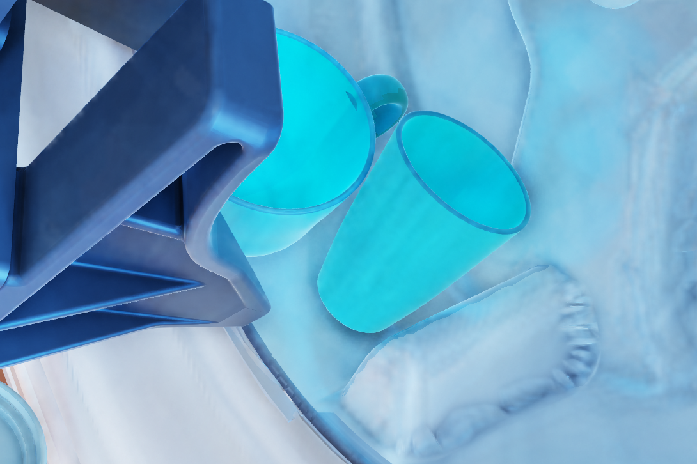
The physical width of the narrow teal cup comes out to 3.4 cm.
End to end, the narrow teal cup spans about 6.0 cm.
